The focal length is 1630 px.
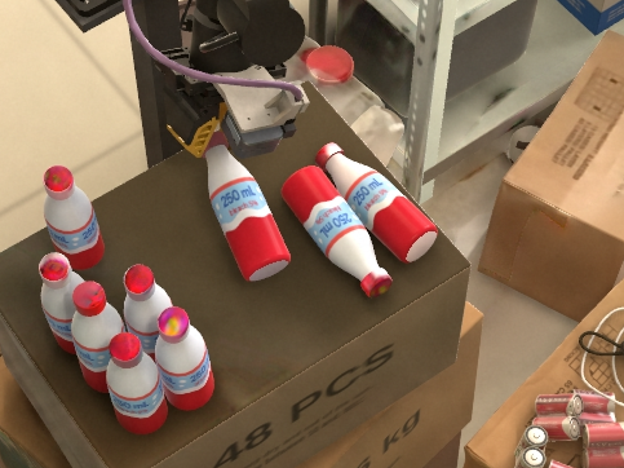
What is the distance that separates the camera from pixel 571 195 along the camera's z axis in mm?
2427

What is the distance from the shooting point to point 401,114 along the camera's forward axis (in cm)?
261.9

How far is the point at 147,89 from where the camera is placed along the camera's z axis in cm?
187.4

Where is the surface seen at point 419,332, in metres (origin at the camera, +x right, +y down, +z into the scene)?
(0.103, 0.095, 1.561)

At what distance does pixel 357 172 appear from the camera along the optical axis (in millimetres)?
1529

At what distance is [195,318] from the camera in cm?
148.7

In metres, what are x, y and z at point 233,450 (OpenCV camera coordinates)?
(-0.072, 0.198, 1.490)

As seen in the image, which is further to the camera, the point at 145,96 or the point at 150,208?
the point at 145,96

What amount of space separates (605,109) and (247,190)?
1.184 metres

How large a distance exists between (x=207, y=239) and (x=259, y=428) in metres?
0.185

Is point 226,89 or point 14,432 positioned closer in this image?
point 226,89

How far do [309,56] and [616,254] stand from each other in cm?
54.7

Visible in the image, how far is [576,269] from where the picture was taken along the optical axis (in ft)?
8.157

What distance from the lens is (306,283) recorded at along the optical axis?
1507 millimetres

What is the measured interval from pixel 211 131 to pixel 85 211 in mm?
133

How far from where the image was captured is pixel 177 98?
1460 mm

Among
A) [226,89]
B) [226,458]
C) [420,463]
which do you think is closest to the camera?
[226,89]
